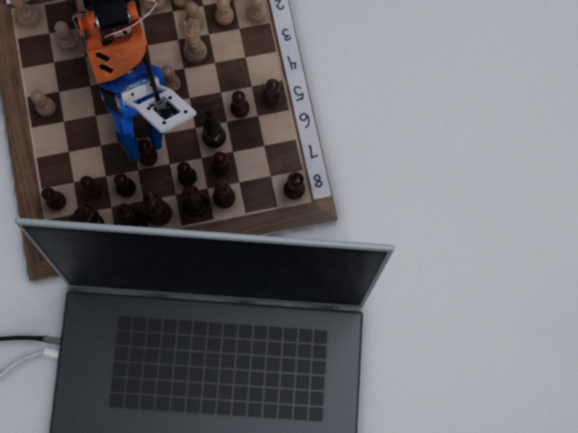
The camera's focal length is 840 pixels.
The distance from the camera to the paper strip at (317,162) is 41 in.
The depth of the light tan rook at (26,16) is 41 in.
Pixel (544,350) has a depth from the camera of 40 in.
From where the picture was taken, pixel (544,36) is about 43 in away.
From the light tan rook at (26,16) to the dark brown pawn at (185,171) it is 12 in.
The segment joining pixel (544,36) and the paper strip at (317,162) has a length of 14 in.
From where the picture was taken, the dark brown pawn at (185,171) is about 39 in away.
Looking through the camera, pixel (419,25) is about 43 in away.
